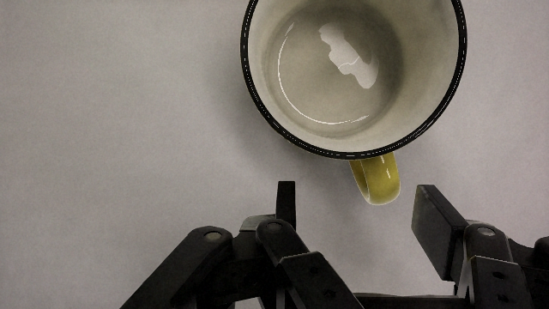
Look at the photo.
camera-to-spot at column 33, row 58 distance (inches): 10.2
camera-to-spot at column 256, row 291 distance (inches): 4.8
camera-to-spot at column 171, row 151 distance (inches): 10.3
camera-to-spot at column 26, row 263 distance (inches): 10.8
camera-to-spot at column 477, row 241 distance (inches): 4.6
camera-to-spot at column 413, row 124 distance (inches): 6.8
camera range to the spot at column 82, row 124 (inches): 10.3
